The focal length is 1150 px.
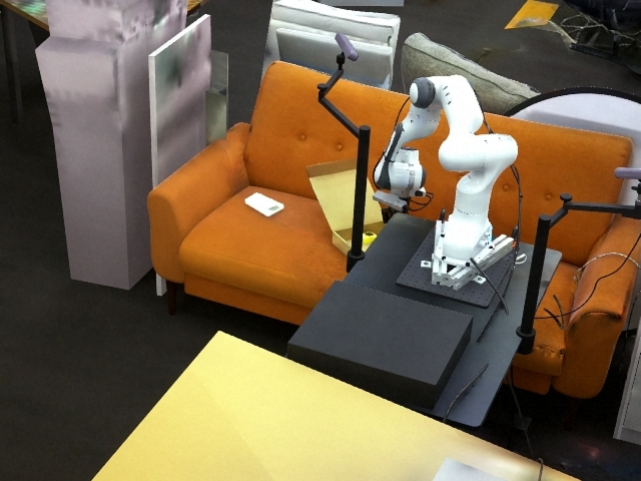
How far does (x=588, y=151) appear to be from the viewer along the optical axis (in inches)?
173.06

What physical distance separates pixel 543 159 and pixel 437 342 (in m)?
1.417

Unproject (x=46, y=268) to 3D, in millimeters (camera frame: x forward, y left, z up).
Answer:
(4997, 1190, -120)

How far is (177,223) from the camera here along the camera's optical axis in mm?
4466

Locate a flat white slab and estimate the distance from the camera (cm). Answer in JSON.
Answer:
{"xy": [269, 209], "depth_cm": 461.5}

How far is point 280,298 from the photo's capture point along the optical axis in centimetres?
436.4

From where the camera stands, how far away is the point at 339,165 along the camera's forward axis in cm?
455.4

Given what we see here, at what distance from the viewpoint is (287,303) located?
439.2 cm

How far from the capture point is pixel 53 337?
4.574m

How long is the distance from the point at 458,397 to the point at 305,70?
2062mm

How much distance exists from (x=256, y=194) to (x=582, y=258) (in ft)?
4.371

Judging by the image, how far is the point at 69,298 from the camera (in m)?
4.810

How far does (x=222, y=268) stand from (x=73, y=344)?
686 mm

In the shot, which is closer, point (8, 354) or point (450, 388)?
point (450, 388)

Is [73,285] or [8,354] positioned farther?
[73,285]

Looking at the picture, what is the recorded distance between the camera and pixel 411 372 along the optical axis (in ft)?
10.303

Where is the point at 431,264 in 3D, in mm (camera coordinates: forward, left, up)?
(3736, -360, -76)

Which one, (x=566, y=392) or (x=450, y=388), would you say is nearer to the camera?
(x=450, y=388)
